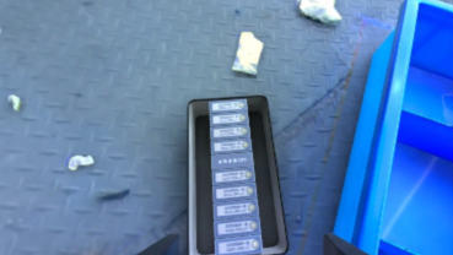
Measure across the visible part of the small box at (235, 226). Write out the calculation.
Physical size ≈ 4.5 cm
Edges: (213, 229), (259, 224)
Size in the image = √((259 - 213)² + (229 - 224)²) = 46 px
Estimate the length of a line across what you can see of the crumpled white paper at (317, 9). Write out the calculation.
Physical size ≈ 6.0 cm
Edges: (299, 9), (336, 9)
Size in the image = 336 - 299 = 37 px
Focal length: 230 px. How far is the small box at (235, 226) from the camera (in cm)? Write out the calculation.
Depth = focal length · physical size / size in the image = 230 · 4.5 / 46 = 22.5 cm
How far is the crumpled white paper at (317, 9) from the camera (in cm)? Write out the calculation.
Depth = focal length · physical size / size in the image = 230 · 6.0 / 37 = 37.3 cm
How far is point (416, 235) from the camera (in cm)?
27.3
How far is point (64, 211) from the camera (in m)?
0.271
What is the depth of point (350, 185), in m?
0.272
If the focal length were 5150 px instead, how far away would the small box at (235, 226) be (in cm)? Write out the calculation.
Depth = focal length · physical size / size in the image = 5150 · 4.5 / 46 = 503.8 cm
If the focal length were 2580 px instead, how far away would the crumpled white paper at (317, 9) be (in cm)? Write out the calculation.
Depth = focal length · physical size / size in the image = 2580 · 6.0 / 37 = 418.4 cm
